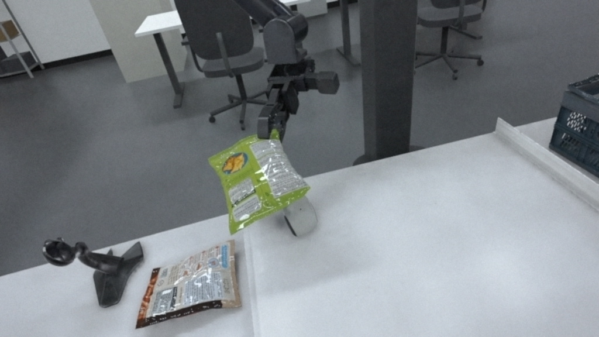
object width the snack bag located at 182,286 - 195 mm
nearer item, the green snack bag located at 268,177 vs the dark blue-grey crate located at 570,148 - The green snack bag
